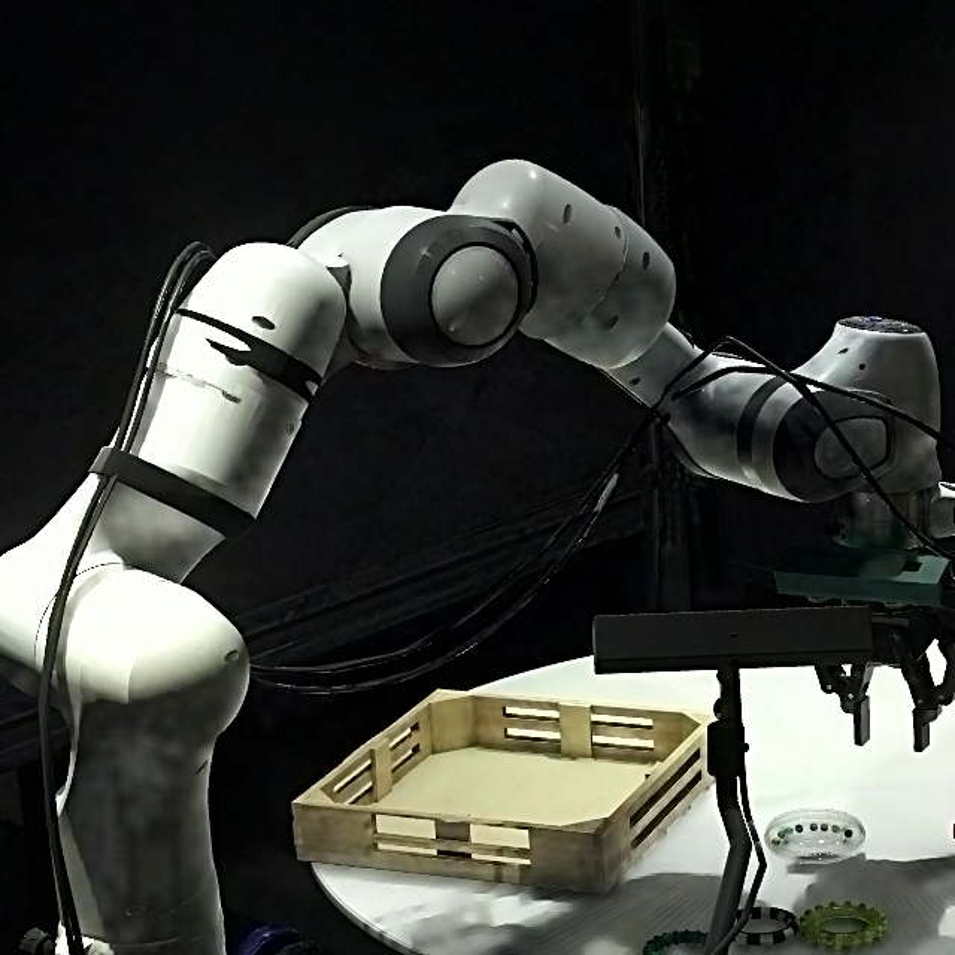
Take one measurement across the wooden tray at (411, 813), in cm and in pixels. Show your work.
Real size: about 31.3 cm
Edges: (326, 775), (689, 805)
Size in pixels = sqrt((689 - 326)^2 + (805 - 775)^2) = 364 px
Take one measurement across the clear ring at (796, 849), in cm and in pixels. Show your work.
Real size: about 8.3 cm
Edges: (764, 836), (865, 836)
Size in pixels = 865 - 764 = 101 px
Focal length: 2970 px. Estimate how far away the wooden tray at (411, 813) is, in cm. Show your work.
Depth = focal length * real size / size in pixels = 2970 * 31.3 / 364 = 255.4 cm
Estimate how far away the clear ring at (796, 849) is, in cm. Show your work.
Depth = focal length * real size / size in pixels = 2970 * 8.3 / 101 = 244.1 cm
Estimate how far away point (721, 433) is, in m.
2.328
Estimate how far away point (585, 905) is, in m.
2.395
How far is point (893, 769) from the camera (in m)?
2.644
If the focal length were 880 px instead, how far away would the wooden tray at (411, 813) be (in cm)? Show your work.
Depth = focal length * real size / size in pixels = 880 * 31.3 / 364 = 75.7 cm
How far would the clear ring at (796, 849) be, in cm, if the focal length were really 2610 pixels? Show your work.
Depth = focal length * real size / size in pixels = 2610 * 8.3 / 101 = 214.5 cm
